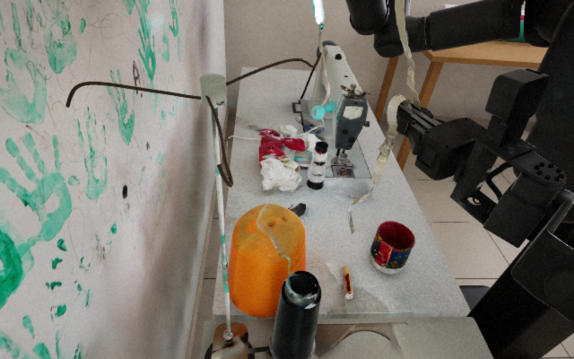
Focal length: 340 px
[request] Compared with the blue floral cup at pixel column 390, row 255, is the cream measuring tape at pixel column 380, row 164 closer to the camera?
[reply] yes
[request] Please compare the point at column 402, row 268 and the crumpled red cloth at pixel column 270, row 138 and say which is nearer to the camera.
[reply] point at column 402, row 268
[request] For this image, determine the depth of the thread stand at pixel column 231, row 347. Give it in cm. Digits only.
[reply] 57.4
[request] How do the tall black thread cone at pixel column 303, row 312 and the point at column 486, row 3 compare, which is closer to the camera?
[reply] tall black thread cone at pixel column 303, row 312
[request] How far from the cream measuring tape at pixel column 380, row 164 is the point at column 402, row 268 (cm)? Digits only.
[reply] 32.5
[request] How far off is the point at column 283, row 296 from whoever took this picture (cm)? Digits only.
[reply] 47.5
